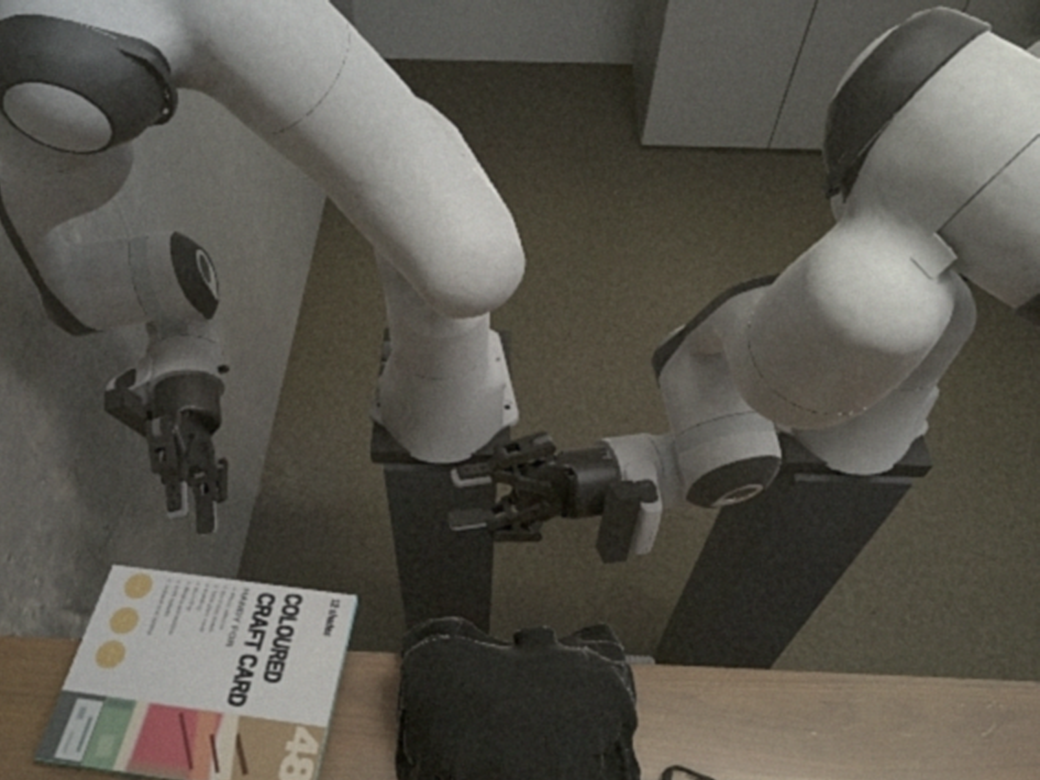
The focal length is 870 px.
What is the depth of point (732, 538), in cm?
130.2
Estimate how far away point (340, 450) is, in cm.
214.3
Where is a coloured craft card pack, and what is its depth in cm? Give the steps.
Pixel: (202, 661)
Opposite edges: (73, 660), (335, 699)
Apparent span = sqrt((335 - 73)^2 + (699 - 660)^2) = 265 px
True span ≈ 28.2 cm
Depth = focal length * true span / apparent span = 870 * 28.2 / 265 = 92.6 cm
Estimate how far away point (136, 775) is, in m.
0.849
